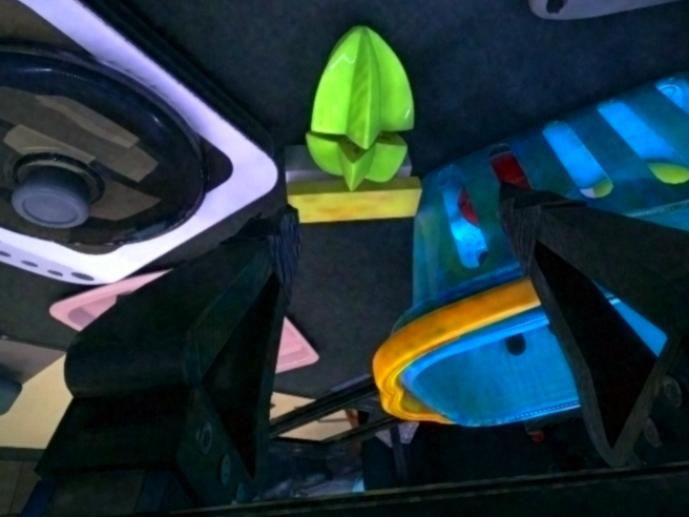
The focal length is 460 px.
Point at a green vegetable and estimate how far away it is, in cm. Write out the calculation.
Position in the image: (369, 92)
Endpoints: (353, 141), (386, 44)
Apparent size = √((386 − 353)² + (141 − 44)²) = 102 px
True size ≈ 4.4 cm
Depth = focal length × true size / apparent size = 460 × 4.4 / 102 = 19.8 cm
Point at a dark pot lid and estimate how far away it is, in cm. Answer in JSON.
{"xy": [43, 156], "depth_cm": 18.3}
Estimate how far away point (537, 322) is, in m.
0.18
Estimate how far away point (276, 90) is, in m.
0.23
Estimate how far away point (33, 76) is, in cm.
16.1
